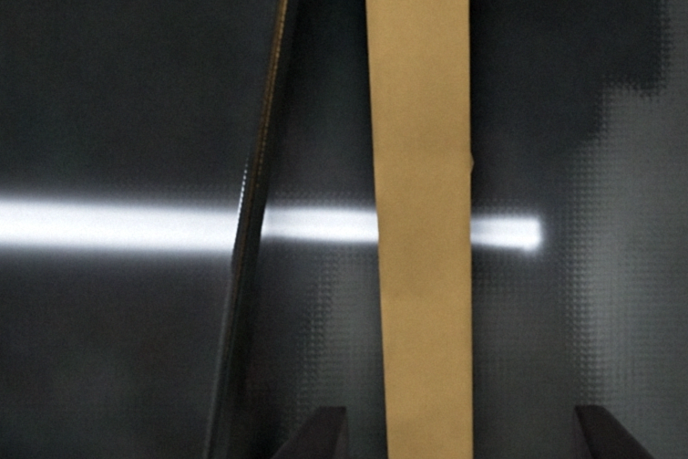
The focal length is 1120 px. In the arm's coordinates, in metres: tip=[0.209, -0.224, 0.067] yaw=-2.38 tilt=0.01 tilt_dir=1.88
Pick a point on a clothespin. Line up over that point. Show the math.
Clothespin: pixel (437, 312)
Where the gripper would land: (457, 334)
Error right in the image ≈ -0.002 m
Error up in the image ≈ 0.003 m
Image right, in the arm's axes = (cos(yaw), sin(yaw)) = (cos(-2.38), sin(-2.38)) = (-0.724, -0.690)
Image up, in the arm's axes = (-sin(yaw), cos(yaw)) = (0.690, -0.724)
Move = error right × image right + error up × image up = -0.002 × (-0.724, -0.690) + 0.003 × (0.690, -0.724) = (0.004, -0.001) m
Goal = tip + move = (0.209, -0.224) + (0.004, -0.001) = (0.213, -0.225) m
Distance to move = √(0.004² + (-0.001)²) = 0.004 m
Lined up before the move (within 0.02 m)? 0.004 < 0.02, so yes
